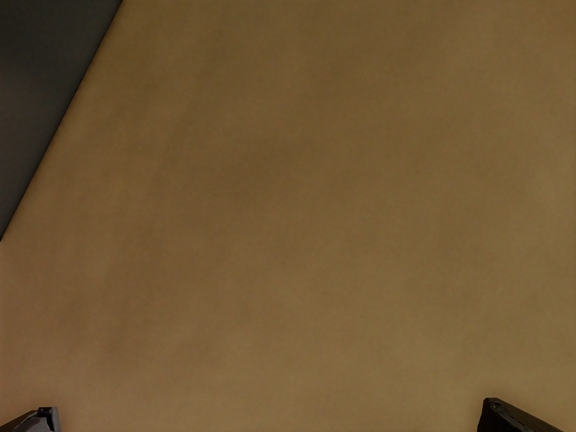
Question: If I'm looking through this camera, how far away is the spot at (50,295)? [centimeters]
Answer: 11.0 centimeters

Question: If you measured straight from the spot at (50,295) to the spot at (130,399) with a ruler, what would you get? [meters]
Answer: 0.033 meters

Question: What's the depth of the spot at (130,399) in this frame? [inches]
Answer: 4.2 inches

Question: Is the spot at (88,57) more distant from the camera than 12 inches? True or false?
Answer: false

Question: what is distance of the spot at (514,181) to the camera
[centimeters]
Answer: 11.5 centimeters

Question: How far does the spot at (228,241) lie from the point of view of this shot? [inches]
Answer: 4.4 inches

